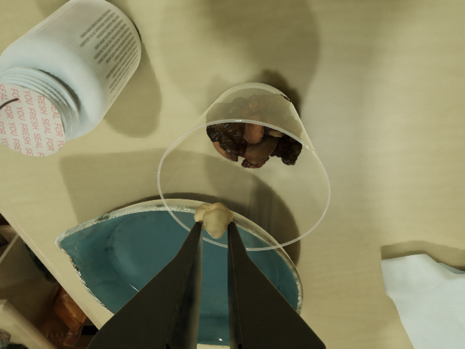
> The white pill bottle near (51, 85) sideways from the fingers: how far?
(A) right: 7 cm (B) left: 7 cm
(B)
> How far does the hand have to reach forward to get level with the white pill bottle near (51, 85)?
2 cm.
> Looking at the wrist camera feed, what's the up/down separation between the white pill bottle near (51, 85) and the gripper's pointing line?
(A) up: 6 cm (B) down: 6 cm
(A)
